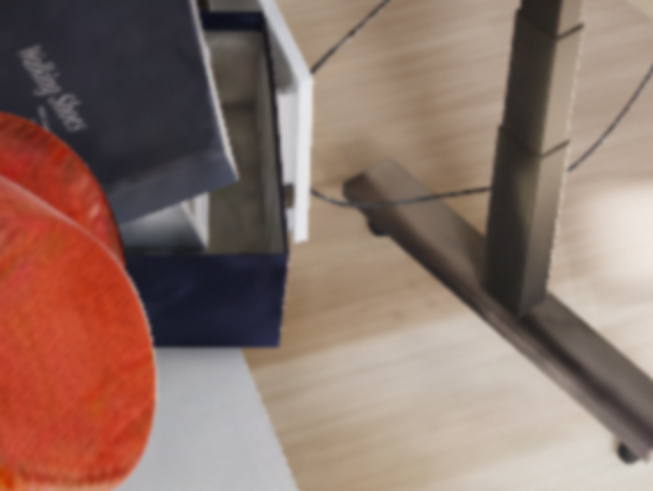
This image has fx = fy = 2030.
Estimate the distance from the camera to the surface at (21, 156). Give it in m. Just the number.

1.06

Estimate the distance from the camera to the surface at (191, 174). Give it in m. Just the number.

1.61

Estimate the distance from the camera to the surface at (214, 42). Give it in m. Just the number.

1.89

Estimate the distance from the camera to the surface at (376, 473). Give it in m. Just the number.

2.41

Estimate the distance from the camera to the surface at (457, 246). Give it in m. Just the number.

2.55

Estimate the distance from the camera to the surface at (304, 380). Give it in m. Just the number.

2.50

